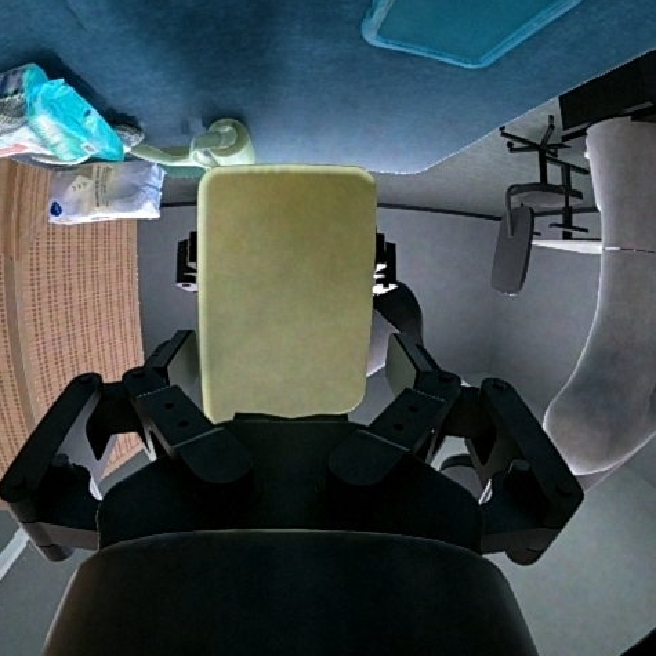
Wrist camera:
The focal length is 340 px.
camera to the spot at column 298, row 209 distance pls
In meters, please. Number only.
0.127

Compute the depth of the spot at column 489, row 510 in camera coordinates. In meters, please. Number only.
0.067

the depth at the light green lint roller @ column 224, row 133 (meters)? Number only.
0.353

